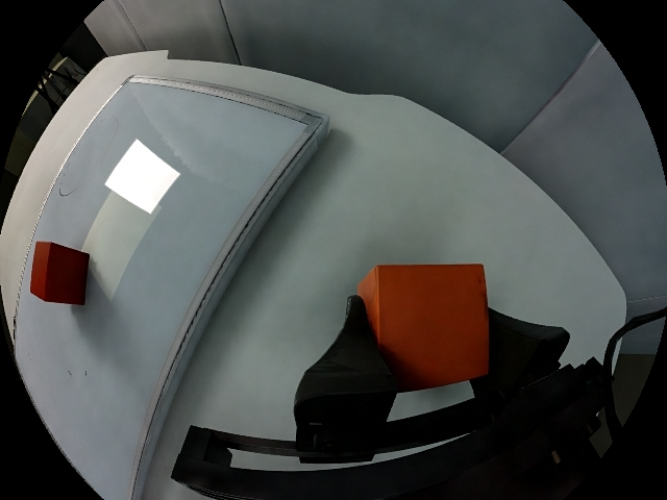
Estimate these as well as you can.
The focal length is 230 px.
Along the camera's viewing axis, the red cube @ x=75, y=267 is 4.6 in out.
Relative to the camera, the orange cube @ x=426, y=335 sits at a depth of 3.1 in.
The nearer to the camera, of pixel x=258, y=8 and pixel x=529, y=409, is pixel x=529, y=409.
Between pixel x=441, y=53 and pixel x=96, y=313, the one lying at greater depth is pixel x=441, y=53.
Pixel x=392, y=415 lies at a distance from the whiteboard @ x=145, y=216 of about 9.6 in.
